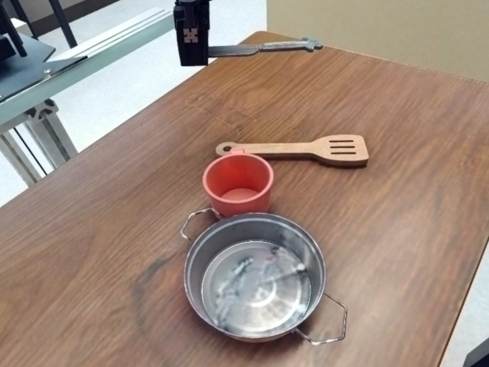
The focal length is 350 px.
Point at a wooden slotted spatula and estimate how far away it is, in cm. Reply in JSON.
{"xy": [340, 144], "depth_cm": 35.2}
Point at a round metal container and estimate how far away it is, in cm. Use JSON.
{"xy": [265, 275], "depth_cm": 27.1}
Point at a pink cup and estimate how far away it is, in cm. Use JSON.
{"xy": [240, 170], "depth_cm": 31.8}
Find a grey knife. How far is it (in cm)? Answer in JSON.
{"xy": [227, 49], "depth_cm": 30.9}
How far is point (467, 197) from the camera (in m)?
0.303
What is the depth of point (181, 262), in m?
0.289
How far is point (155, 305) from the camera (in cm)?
26.6
